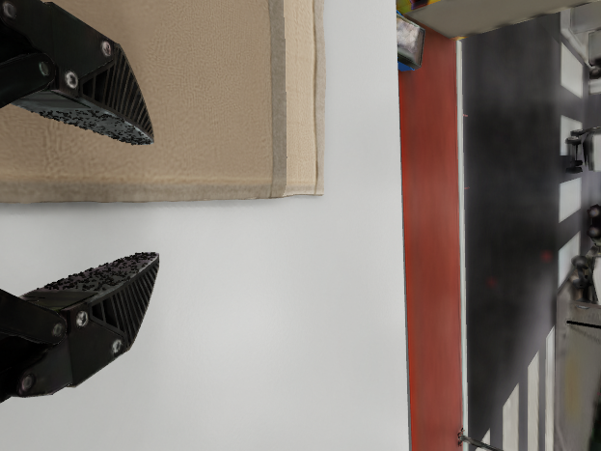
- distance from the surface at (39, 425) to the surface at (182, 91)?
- 21.0cm.
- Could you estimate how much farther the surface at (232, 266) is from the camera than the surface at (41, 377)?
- 19.9cm.
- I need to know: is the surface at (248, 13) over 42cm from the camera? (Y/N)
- N.
